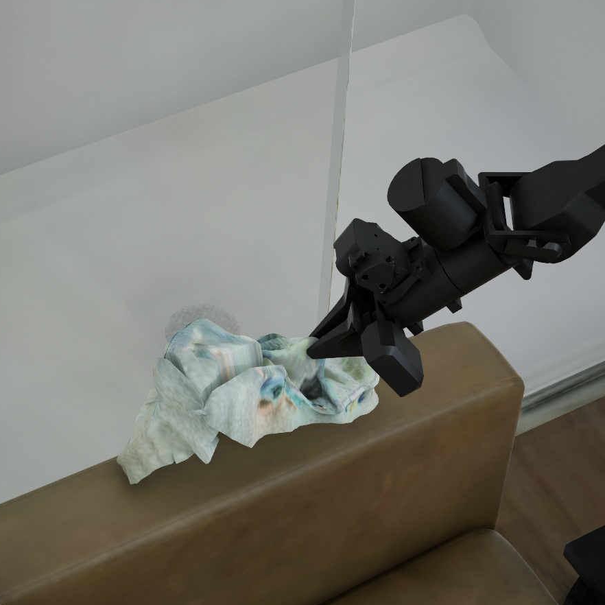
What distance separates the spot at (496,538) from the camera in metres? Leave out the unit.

1.99

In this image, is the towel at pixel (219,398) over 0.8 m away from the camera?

Yep

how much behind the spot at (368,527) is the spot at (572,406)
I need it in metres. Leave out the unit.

0.83

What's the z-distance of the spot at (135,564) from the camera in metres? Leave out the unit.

1.69

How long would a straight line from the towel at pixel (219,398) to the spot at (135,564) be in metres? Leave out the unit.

0.19

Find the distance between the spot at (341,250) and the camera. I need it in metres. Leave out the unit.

1.59

